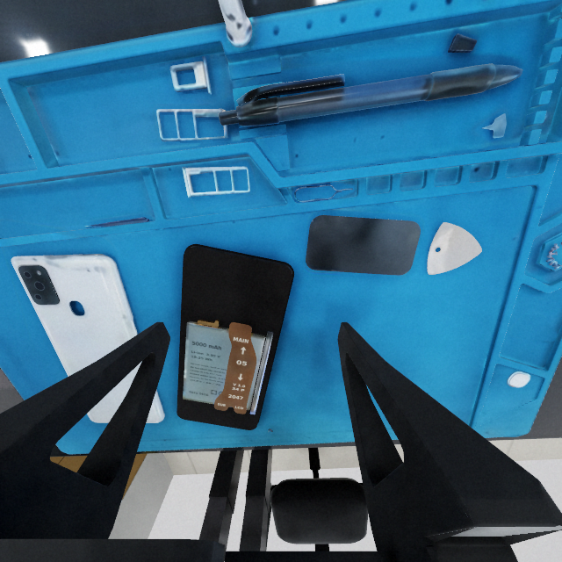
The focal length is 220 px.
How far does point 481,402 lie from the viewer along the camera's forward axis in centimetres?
18.5

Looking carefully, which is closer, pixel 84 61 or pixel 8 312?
pixel 84 61

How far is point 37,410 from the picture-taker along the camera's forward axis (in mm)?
61

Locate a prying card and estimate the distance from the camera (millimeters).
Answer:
(369, 238), 139 millimeters

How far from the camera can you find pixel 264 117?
109mm

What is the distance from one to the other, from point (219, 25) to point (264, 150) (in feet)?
0.171

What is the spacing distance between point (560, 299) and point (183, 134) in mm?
268

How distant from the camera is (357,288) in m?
0.154

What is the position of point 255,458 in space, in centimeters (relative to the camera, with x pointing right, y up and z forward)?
(-7.4, -50.5, 62.3)

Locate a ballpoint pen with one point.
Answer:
(440,82)

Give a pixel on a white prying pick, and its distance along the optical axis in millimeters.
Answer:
[463, 251], 140 millimeters

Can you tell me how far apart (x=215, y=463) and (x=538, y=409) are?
1.806 meters

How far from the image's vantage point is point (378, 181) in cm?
12.9

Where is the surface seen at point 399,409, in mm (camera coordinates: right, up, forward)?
(33, -36, 61)

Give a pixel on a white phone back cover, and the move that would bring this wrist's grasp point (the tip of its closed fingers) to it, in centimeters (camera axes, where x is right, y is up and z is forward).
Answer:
(93, 327), offset (-12.7, -0.9, 4.9)

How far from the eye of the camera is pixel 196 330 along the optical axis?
6.32 inches

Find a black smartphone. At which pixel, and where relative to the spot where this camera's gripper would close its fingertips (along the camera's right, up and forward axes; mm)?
[236, 340], offset (-18, -18, 45)

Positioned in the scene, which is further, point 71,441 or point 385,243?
point 71,441

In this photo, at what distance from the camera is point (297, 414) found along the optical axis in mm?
200

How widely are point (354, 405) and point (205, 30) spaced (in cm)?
18.2

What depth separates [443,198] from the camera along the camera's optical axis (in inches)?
5.16
